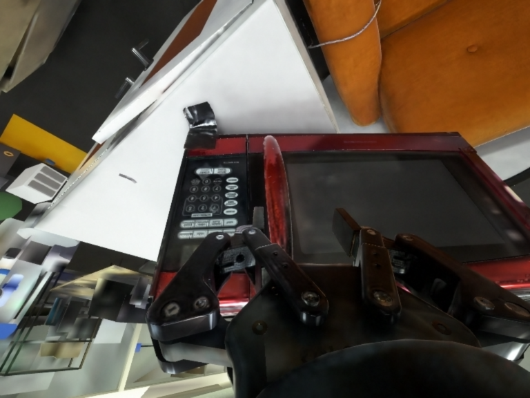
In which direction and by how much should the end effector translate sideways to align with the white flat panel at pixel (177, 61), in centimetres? 17.4 cm to the left
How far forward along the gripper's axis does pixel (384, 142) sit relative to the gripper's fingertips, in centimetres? About 18.9 cm
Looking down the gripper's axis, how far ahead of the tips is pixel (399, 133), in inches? About 8.3 in
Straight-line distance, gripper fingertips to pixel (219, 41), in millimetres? About 272 mm
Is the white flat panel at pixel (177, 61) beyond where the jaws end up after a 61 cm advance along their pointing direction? Nope
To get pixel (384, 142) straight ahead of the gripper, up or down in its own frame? Up
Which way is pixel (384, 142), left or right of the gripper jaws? Right
